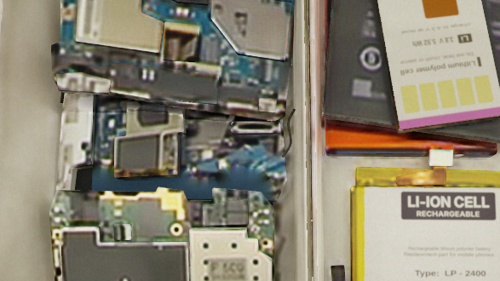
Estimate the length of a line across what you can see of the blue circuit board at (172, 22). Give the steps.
Actual size ~ 7.2 cm
Endpoints: (60, 7), (293, 39)
Size in the image = sqrt((293 - 60)**2 + (39 - 7)**2) = 235 px
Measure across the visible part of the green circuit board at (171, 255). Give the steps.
Actual size ~ 6.8 cm
Endpoints: (53, 255), (274, 255)
Size in the image = 274 - 53 = 221 px
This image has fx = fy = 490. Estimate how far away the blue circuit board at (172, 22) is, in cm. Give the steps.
Depth = focal length * actual size / size in the image = 490 * 7.2 / 235 = 15.0 cm
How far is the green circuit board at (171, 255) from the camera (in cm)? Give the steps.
Depth = focal length * actual size / size in the image = 490 * 6.8 / 221 = 15.1 cm
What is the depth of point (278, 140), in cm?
16.7
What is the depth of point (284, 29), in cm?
16.3
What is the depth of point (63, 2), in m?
0.15
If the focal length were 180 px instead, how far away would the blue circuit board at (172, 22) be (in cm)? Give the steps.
Depth = focal length * actual size / size in the image = 180 * 7.2 / 235 = 5.5 cm
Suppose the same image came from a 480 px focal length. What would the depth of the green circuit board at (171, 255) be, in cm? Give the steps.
Depth = focal length * actual size / size in the image = 480 * 6.8 / 221 = 14.8 cm
